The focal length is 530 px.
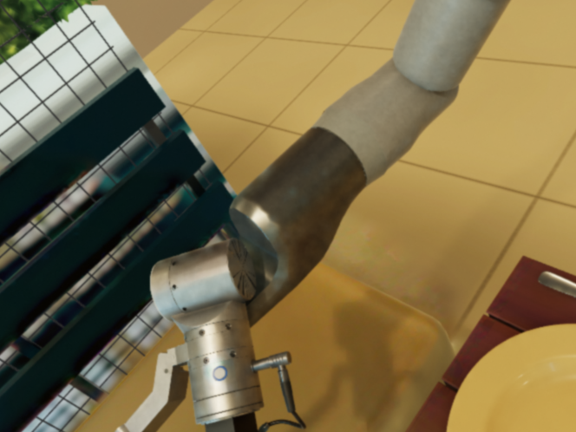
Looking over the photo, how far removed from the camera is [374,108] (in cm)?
53.2

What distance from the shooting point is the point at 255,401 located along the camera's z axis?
1.458ft

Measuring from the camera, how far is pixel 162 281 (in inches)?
18.70

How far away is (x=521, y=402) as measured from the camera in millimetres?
477

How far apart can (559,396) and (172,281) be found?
357 millimetres

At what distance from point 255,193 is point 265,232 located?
0.131ft

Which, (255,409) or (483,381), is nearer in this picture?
(255,409)

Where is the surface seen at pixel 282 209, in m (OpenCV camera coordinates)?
(-0.005, -0.007, 0.490)

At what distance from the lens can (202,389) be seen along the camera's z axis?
1.448 ft

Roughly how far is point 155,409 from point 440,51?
42.0 centimetres

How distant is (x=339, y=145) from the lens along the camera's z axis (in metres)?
0.516

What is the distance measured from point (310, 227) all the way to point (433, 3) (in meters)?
0.241

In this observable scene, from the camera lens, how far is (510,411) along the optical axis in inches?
18.73

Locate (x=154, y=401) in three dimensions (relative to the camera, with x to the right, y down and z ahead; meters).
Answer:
(-0.113, 0.157, 0.469)

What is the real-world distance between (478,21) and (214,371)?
0.387 metres

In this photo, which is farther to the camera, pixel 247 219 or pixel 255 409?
pixel 247 219

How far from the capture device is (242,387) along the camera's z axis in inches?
17.36

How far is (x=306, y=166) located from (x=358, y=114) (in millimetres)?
81

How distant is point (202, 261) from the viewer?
18.40 inches

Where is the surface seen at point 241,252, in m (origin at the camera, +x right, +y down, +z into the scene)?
(-0.042, 0.032, 0.491)

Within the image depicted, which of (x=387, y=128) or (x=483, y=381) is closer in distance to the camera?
(x=483, y=381)
